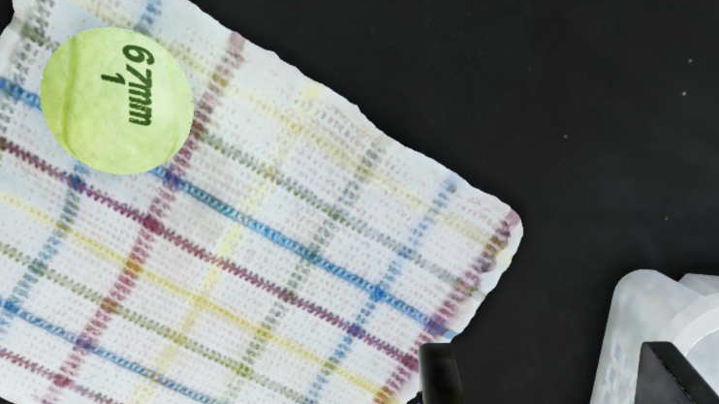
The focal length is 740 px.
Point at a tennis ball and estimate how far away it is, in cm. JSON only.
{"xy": [121, 88], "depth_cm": 32.0}
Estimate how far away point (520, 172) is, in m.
0.414
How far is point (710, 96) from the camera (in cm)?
40.7
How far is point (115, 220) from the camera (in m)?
0.401
